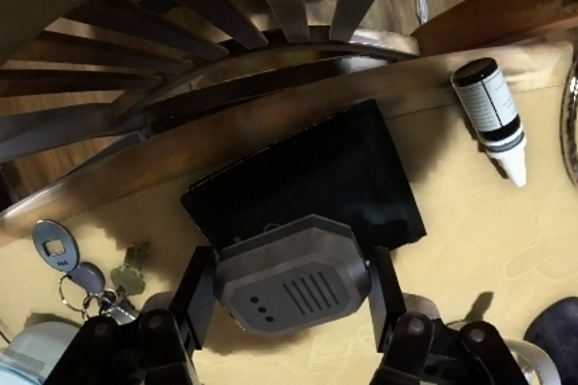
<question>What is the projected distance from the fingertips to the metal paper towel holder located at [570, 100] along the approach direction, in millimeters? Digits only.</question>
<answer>49</answer>
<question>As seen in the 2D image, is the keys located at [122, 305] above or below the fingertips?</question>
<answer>Below.</answer>
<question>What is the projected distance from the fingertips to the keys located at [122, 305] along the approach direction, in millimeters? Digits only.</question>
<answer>46</answer>
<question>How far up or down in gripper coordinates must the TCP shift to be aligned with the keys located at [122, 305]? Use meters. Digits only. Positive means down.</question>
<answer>0.089</answer>
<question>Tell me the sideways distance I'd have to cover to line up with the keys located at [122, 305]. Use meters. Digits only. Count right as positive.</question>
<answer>-0.138</answer>
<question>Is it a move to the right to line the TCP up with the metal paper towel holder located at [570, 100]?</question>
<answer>Yes.</answer>
